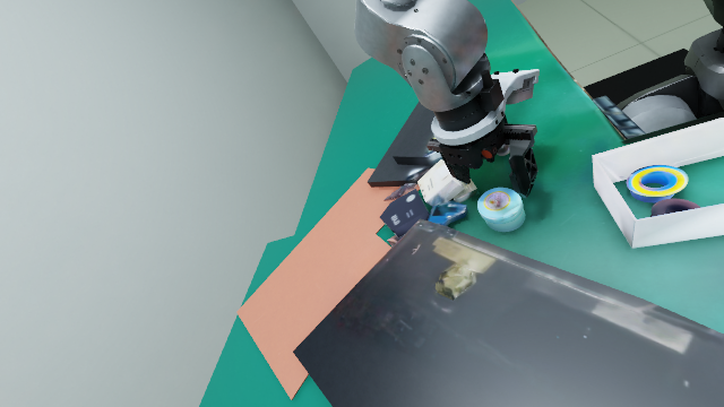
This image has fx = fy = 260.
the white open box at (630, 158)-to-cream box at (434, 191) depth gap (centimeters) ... 13
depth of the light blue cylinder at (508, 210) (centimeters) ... 32
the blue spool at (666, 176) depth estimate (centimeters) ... 27
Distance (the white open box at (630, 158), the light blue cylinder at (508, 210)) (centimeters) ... 13
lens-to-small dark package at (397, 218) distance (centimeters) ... 44
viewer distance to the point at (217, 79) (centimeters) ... 153
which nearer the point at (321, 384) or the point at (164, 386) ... point at (321, 384)
